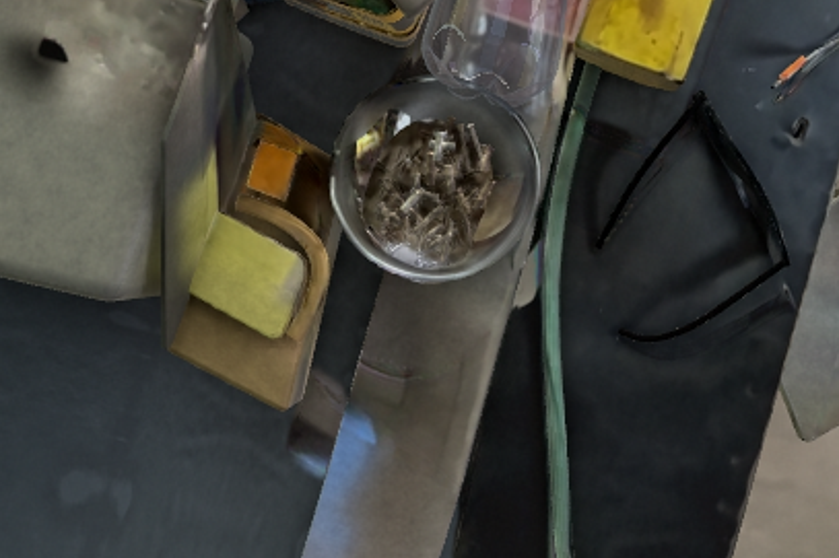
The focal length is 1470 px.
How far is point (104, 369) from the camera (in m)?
1.24
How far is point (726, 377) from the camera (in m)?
1.28
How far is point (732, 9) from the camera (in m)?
1.28
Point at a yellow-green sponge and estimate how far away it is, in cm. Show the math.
Location: (225, 268)
Opposite edges: (203, 251), (296, 302)
Size in the image = √((296 - 203)² + (302 - 251)²) = 106 px
True size ≈ 8.2 cm
Distance = focal length · true size / size in the image = 1470 · 8.2 / 106 = 113.7 cm
